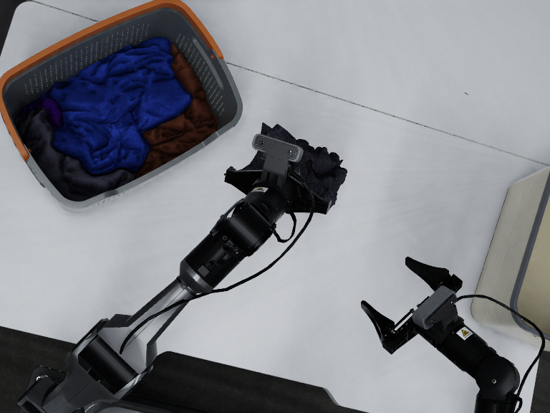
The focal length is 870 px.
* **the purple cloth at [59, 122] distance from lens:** 161 centimeters.
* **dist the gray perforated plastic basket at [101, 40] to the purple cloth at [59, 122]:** 18 centimeters.
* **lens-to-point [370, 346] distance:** 173 centimeters.
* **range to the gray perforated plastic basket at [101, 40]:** 155 centimeters.
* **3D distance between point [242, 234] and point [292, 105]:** 67 centimeters.
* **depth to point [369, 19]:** 183 centimeters.
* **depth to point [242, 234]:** 115 centimeters.
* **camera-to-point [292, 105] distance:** 177 centimeters.
